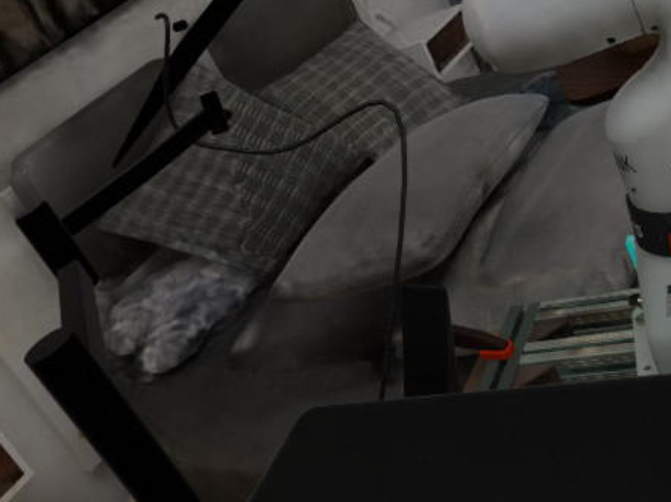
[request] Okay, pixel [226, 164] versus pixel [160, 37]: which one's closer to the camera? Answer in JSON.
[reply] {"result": "pixel [226, 164]"}
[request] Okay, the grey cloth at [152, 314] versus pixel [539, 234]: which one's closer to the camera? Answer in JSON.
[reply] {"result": "pixel [539, 234]"}
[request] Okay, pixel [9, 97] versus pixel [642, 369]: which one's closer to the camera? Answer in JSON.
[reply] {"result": "pixel [642, 369]"}
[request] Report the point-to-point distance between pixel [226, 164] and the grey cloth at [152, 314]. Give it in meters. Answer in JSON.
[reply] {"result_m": 0.42}
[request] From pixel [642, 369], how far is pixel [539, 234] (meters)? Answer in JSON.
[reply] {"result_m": 0.70}
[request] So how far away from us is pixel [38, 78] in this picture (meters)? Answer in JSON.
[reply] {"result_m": 2.39}
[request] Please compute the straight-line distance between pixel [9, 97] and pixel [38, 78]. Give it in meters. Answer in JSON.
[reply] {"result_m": 0.11}
